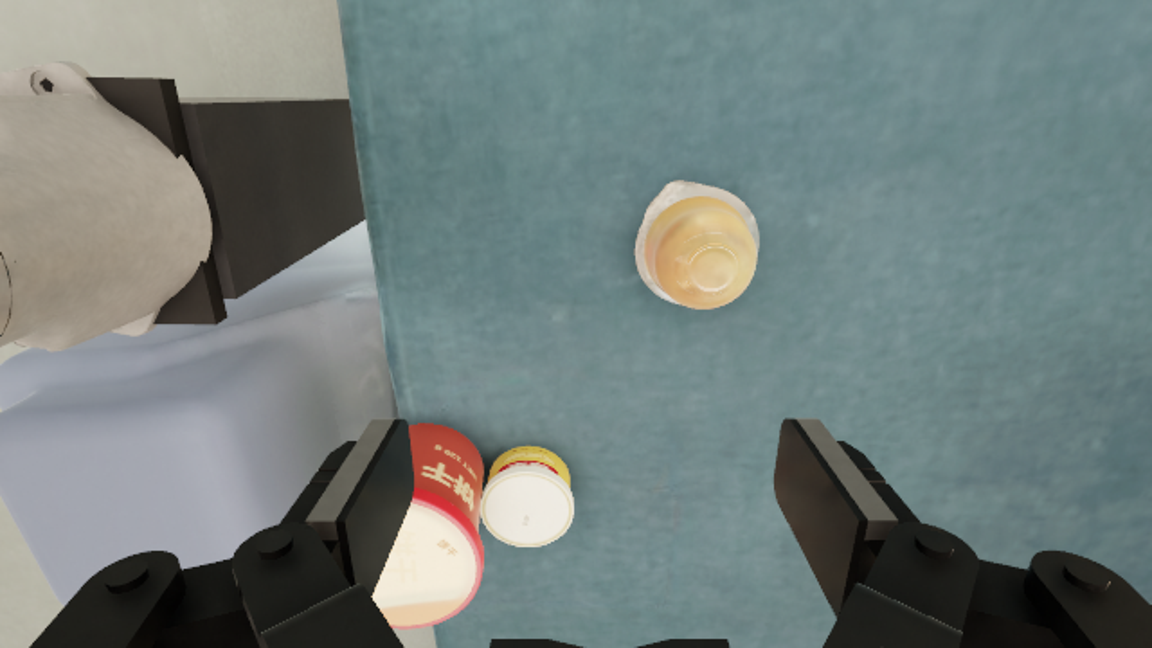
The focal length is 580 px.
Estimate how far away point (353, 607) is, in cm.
7.2
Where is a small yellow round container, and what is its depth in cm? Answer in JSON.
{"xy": [542, 461], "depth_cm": 47.3}
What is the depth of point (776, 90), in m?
0.388
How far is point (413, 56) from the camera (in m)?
0.379
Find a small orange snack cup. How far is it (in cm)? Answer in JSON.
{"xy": [699, 236], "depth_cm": 37.4}
